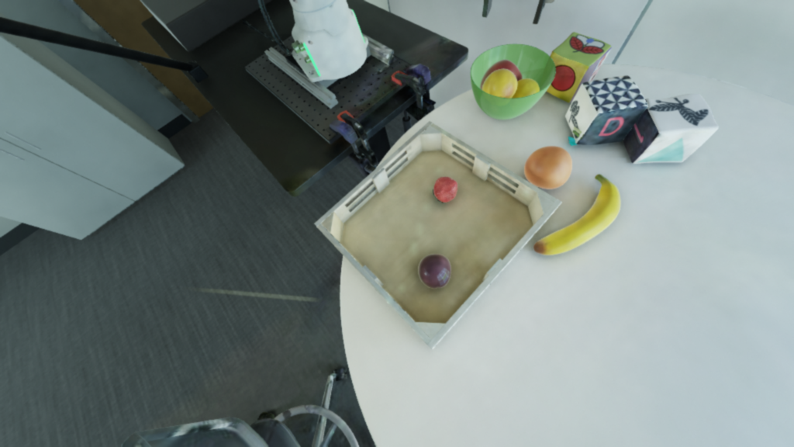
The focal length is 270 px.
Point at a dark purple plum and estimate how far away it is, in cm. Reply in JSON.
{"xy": [433, 273], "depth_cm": 40.1}
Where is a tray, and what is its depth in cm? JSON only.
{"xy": [383, 220], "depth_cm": 50.8}
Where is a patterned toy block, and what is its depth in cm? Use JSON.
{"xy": [597, 120], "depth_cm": 45.3}
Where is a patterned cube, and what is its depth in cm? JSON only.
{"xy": [663, 123], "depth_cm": 41.5}
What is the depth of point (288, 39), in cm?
84.0
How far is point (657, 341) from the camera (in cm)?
36.8
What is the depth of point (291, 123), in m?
0.693
